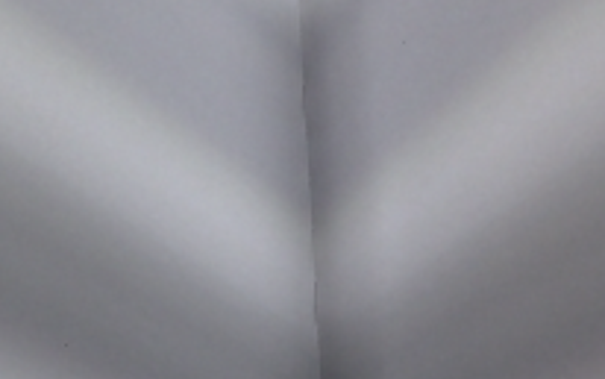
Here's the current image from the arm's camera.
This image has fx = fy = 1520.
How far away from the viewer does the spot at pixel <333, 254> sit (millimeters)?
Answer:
86
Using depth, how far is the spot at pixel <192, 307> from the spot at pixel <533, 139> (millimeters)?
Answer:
21
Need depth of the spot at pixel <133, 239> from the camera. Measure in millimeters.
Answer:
73
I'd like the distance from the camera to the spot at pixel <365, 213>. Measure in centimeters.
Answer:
8.2
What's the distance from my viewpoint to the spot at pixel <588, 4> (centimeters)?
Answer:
6.2
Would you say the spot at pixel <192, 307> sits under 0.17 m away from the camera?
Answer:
Yes.
